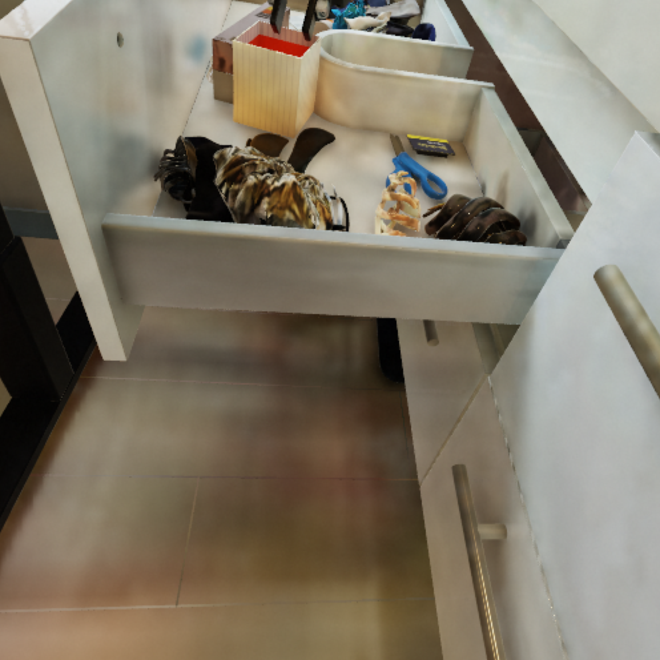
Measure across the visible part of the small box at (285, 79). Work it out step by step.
Actual size ≈ 9.5 cm
Endpoints: (233, 74), (316, 83)
Size in the image = √((316 − 233)² + (83 − 74)²) = 83 px
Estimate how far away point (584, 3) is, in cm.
31.8
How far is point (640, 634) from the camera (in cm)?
23.4
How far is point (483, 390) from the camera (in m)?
0.430
